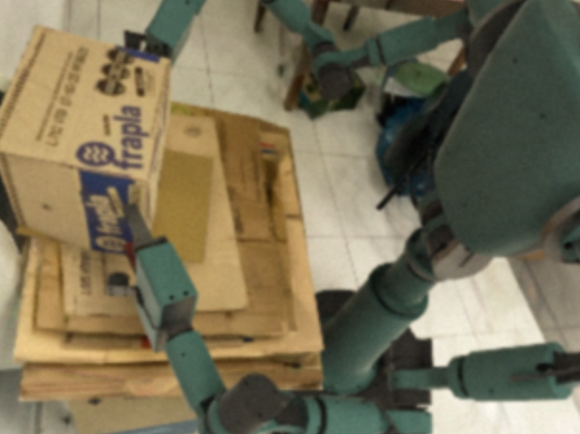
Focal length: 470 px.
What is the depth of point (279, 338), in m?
0.83
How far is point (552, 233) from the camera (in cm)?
59.0
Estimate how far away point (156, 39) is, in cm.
68.8
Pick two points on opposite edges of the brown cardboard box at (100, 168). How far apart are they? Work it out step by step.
Real size: about 28.9 cm
Opposite edges: (83, 247), (127, 48)
Apparent size = sqrt((127 - 83)^2 + (247 - 48)^2) = 204 px
